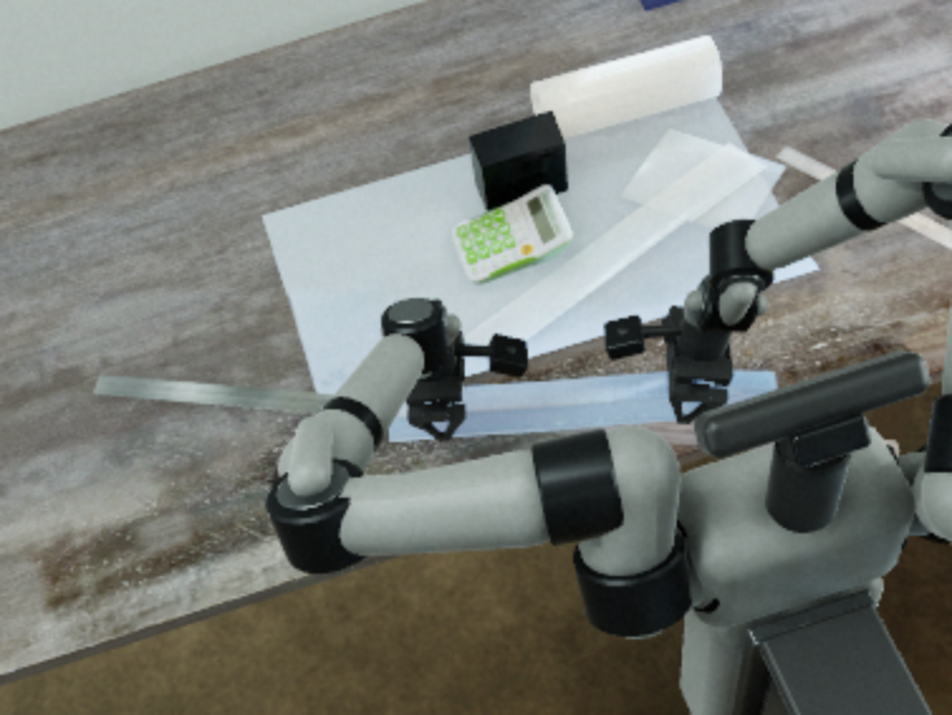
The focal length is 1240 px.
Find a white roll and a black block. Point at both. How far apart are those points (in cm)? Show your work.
White roll: at (657, 72), depth ≈ 172.5 cm
Black block: at (541, 157), depth ≈ 166.9 cm
Offset across the image ≈ 21.4 cm
Depth offset = 172.5 - 166.9 = 5.6 cm
Total distance = √(offset across the image² + depth offset²) = √(21.4² + 5.6²) = 22.1 cm
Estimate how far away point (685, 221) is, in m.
1.672
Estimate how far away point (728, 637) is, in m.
1.144
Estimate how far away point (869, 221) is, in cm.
110.5
